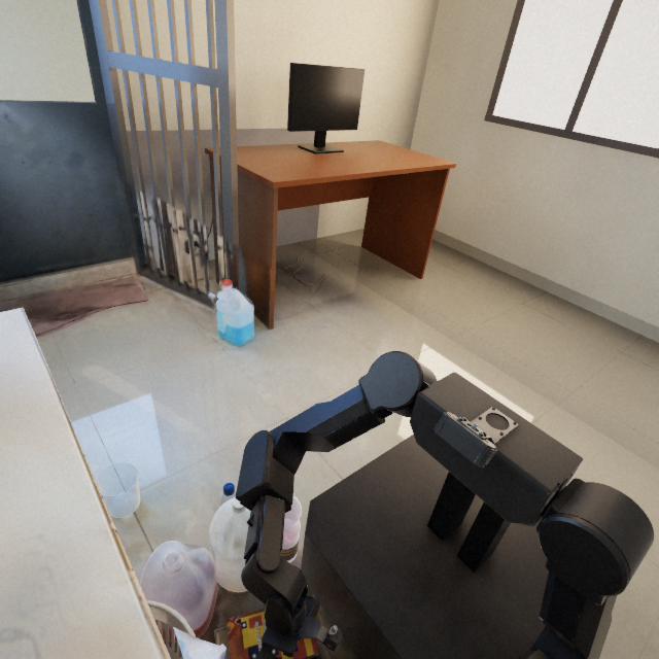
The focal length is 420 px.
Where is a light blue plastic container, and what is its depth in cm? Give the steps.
Location: (241, 322)
Edges: (232, 285), (238, 345)
Apparent size = sqrt((238 - 232)^2 + (345 - 285)^2) = 60 px
Actual size: about 29.7 cm
Distance = focal length * actual size / apparent size = 420 * 29.7 / 60 = 207.9 cm
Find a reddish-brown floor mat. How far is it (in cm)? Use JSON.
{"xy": [100, 299], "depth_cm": 224.1}
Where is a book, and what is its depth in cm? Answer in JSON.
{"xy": [233, 623], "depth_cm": 101.2}
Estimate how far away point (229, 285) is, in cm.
189.3
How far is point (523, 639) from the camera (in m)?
0.882
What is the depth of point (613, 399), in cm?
198.5
